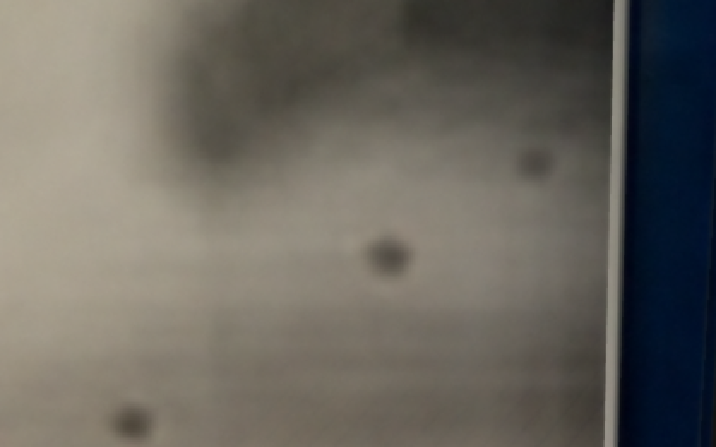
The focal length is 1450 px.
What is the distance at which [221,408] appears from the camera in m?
0.158

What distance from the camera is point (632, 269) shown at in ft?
0.282

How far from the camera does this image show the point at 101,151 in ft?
0.483

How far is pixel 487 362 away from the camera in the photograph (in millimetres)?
153

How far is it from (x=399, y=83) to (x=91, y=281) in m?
0.039

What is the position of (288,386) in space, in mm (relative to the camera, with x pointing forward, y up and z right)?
(156, -17, -7)

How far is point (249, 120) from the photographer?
14.4 centimetres

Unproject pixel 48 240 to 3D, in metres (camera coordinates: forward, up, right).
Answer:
(0.152, -0.002, -0.031)

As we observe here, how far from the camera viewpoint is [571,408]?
0.505ft

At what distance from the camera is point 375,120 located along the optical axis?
0.469 ft

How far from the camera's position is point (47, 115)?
14.6 centimetres

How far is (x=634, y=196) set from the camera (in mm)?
84

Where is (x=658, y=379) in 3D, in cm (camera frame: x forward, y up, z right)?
(8.9, -1.0, 1.9)
